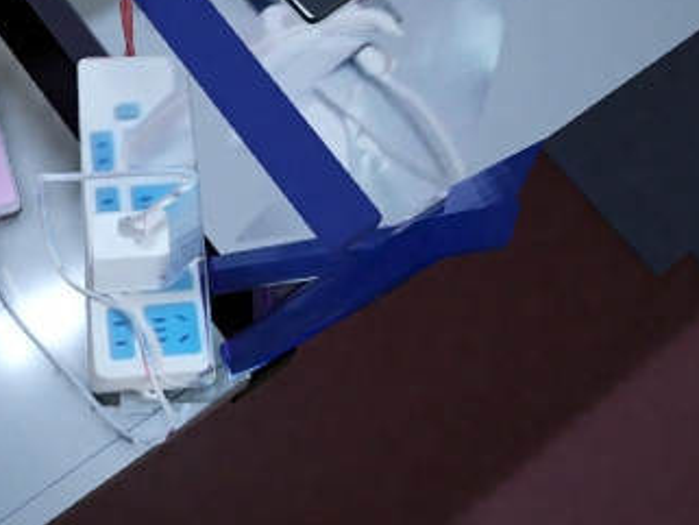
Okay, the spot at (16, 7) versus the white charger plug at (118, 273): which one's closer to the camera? the white charger plug at (118, 273)
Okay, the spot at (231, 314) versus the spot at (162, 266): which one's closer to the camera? the spot at (162, 266)
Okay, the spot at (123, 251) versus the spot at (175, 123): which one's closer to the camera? the spot at (123, 251)
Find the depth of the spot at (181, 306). 70.2 centimetres
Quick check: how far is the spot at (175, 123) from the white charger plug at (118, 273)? 13.6 centimetres
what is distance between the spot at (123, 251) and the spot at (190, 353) 9.0 centimetres
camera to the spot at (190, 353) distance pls 69.3 centimetres
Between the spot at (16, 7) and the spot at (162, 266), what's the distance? 29.1 centimetres
